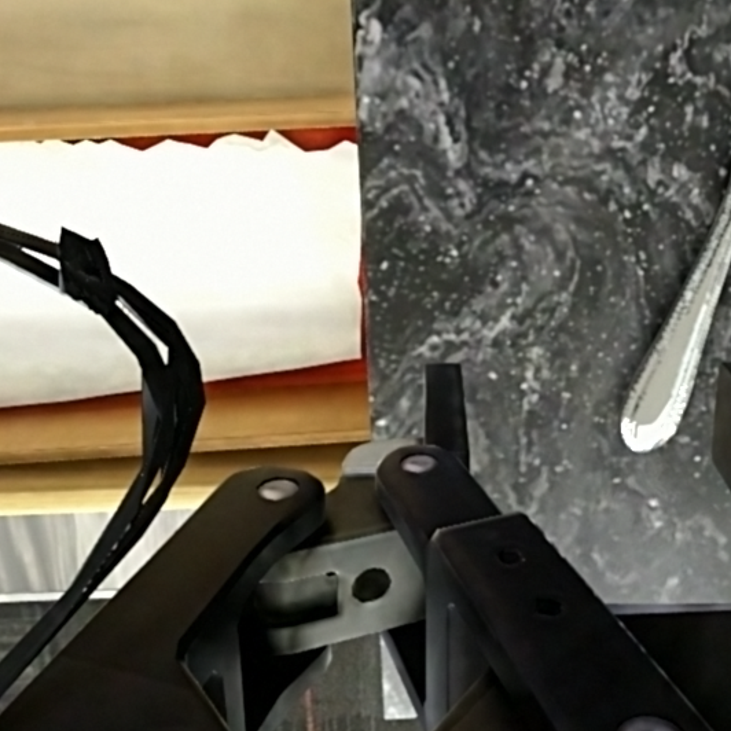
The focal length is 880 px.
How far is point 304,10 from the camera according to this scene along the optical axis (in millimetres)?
401

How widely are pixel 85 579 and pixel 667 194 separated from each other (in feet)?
0.796

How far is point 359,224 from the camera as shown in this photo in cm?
43.0

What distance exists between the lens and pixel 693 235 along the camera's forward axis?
282 millimetres

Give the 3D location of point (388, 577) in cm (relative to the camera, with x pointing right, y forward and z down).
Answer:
(0.4, 12.4, 2.8)

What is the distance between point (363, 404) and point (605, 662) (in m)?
0.366

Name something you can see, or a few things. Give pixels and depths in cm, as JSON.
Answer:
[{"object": "silver knife", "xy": [660, 414], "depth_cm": 29.8}]

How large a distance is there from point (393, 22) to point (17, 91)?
0.782ft

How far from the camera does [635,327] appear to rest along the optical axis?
0.977ft

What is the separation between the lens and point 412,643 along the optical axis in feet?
0.404

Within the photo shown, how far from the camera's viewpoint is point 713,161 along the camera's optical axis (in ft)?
0.890

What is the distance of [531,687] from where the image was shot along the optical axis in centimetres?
7.8

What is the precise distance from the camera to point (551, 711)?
0.245 ft

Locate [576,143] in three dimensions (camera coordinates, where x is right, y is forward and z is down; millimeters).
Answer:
(69, 273, -73)

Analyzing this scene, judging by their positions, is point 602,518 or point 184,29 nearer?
point 602,518

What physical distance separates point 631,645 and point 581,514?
0.259 meters
